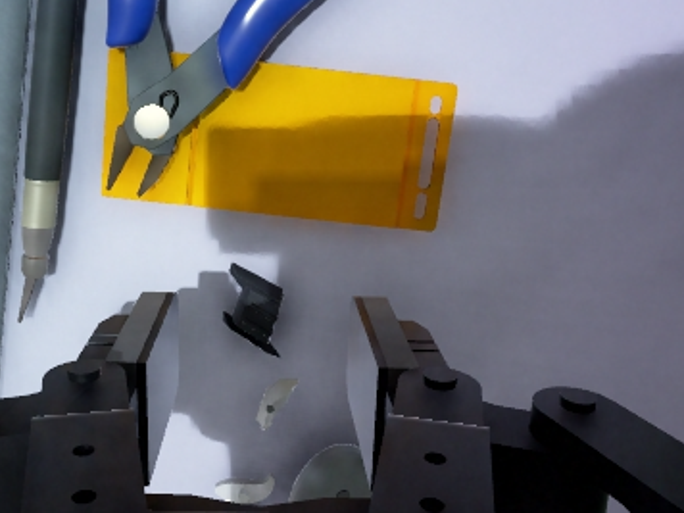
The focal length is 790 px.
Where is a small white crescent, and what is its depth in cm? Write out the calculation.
Pixel: (241, 490)
Edges: (217, 493), (272, 486)
Apparent span = sqrt((272 - 217)^2 + (493 - 486)^2) = 55 px
Physical span ≈ 1.5 cm
Depth = focal length * physical span / apparent span = 790 * 1.5 / 55 = 21.5 cm
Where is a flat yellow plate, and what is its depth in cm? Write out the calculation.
Pixel: (244, 139)
Edges: (105, 121), (447, 158)
Apparent span = sqrt((447 - 105)^2 + (158 - 121)^2) = 344 px
Physical span ≈ 8.4 cm
Depth = focal length * physical span / apparent span = 790 * 8.4 / 344 = 19.3 cm
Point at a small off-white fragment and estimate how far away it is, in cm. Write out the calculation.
Pixel: (273, 396)
Edges: (259, 420), (287, 378)
Apparent span = sqrt((287 - 259)^2 + (420 - 378)^2) = 50 px
Physical span ≈ 1.4 cm
Depth = focal length * physical span / apparent span = 790 * 1.4 / 50 = 22.1 cm
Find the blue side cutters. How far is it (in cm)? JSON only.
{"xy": [152, 87], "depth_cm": 18.4}
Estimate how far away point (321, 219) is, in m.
0.197
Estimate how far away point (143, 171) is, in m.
0.195
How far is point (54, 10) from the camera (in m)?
0.179
